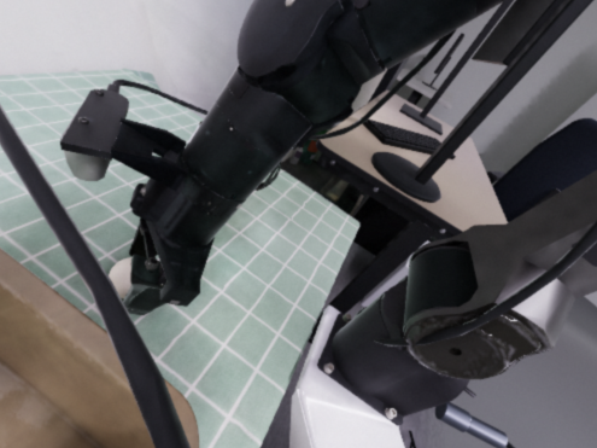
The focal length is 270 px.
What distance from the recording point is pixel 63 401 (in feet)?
0.515

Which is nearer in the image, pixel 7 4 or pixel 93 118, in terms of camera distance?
pixel 93 118

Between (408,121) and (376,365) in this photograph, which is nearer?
(376,365)

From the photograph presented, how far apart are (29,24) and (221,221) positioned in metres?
0.517

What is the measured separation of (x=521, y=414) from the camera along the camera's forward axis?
4.491 feet

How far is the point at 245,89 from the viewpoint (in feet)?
0.510

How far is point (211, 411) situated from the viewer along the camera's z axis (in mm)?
208

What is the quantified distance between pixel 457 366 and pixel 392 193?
1.859 feet

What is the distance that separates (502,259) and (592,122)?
61.47 inches

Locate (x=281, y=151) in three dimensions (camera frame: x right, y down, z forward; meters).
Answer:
(-0.013, -0.046, 0.179)

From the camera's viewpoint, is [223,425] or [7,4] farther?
[7,4]

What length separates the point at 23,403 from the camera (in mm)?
157

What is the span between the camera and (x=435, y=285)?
0.201 m

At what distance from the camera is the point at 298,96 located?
0.522 ft

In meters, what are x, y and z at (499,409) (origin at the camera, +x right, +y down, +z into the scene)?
(0.947, 0.899, 1.329)

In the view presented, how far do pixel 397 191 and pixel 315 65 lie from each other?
0.609 metres

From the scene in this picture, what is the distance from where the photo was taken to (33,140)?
331 mm

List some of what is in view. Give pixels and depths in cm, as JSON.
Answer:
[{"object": "keyboard", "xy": [419, 144], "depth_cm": 105.1}]
